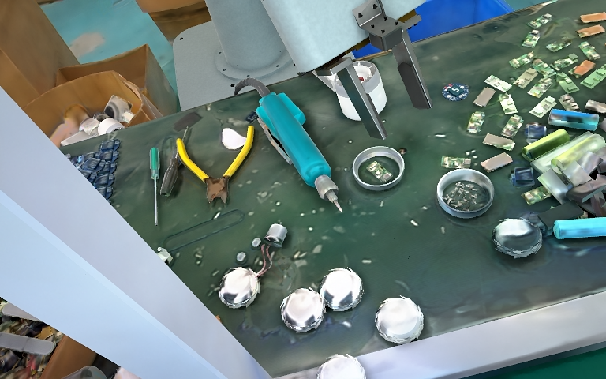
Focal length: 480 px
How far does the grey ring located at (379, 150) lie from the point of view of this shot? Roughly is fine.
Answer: Roughly 57 centimetres from the viewpoint.
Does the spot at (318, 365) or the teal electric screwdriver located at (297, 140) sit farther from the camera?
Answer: the teal electric screwdriver located at (297, 140)
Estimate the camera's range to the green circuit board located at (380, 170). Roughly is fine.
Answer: 56 centimetres, roughly.
